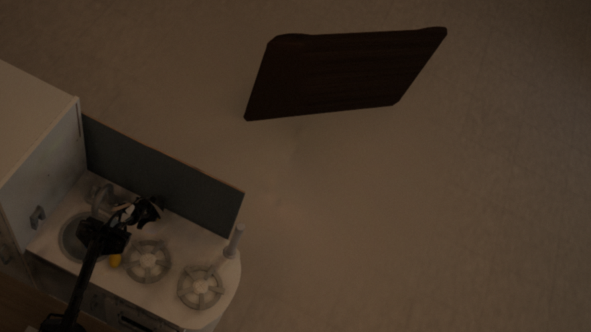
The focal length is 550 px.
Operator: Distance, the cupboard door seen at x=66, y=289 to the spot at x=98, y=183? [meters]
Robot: 0.37
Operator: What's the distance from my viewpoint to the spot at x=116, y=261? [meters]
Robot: 1.54
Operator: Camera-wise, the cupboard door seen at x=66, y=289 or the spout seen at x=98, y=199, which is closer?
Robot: spout
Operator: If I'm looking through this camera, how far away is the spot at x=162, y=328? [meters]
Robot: 1.61
